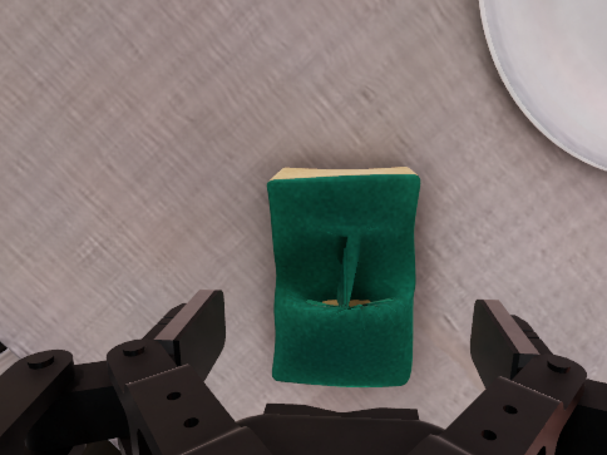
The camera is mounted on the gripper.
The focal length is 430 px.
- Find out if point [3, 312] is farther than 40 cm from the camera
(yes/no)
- no
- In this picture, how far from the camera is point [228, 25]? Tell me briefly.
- 19.1 cm, roughly.
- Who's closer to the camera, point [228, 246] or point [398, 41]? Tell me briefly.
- Point [398, 41], it seems.
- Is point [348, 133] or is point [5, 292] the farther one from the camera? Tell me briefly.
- Point [5, 292], by depth.
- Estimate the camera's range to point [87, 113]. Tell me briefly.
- Its depth is about 20.9 cm.
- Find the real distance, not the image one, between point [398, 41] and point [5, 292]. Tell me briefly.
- Roughly 22.5 cm in a straight line.
